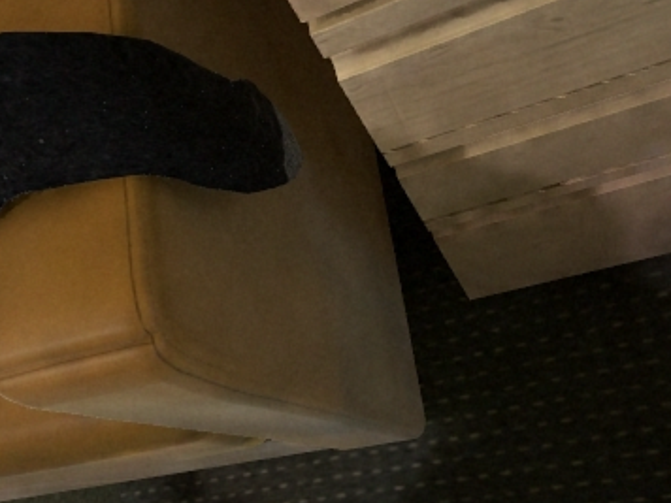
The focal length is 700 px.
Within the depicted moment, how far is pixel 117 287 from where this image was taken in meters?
0.296

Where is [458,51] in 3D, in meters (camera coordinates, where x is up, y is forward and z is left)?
(0.099, 0.373, -0.060)

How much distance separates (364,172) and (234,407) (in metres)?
0.499

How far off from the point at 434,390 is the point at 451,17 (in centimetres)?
64.4

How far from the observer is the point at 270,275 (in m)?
0.443

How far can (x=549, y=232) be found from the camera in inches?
26.54

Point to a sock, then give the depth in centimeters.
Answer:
(48, 87), 29.1 centimeters

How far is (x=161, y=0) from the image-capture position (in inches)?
15.21

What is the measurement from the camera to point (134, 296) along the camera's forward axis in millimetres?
294

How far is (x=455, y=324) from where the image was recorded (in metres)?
0.945

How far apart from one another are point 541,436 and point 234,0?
0.630 meters

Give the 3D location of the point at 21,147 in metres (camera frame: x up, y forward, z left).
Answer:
(0.046, 0.300, 0.139)

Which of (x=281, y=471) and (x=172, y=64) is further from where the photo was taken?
(x=281, y=471)

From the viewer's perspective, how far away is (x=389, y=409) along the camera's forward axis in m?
0.670

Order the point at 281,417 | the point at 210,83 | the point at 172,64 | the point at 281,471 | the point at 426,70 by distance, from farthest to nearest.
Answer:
1. the point at 281,471
2. the point at 281,417
3. the point at 426,70
4. the point at 210,83
5. the point at 172,64

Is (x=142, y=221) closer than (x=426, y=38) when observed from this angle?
Yes

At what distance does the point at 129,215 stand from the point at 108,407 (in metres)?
0.111

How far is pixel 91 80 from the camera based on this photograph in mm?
298
